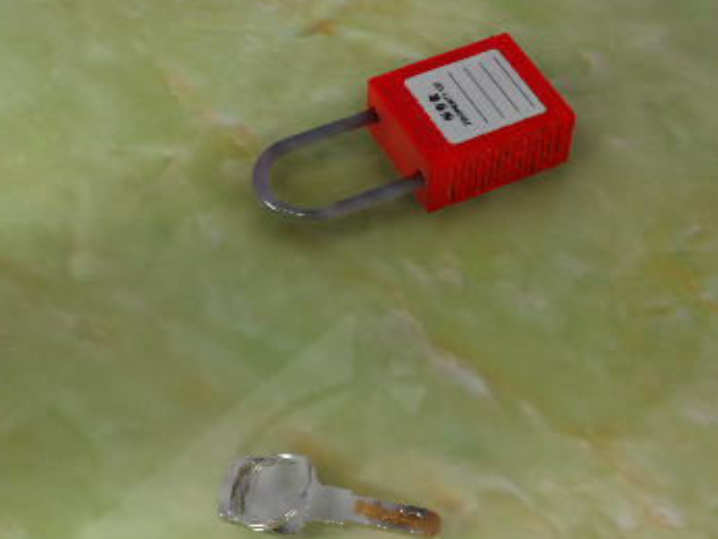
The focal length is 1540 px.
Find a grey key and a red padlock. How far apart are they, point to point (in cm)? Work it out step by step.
Grey key: at (274, 484), depth ≈ 36.4 cm
Red padlock: at (490, 106), depth ≈ 42.1 cm
Difference in the image plane ≈ 11.1 cm
Depth difference = 42.1 - 36.4 = 5.7 cm
Total distance = sqrt(difference in the image plane^2 + depth difference^2) = sqrt(11.1^2 + 5.7^2) = 12.5 cm
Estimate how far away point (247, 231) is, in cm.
41.7
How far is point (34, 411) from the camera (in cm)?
37.9
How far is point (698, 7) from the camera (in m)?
0.478
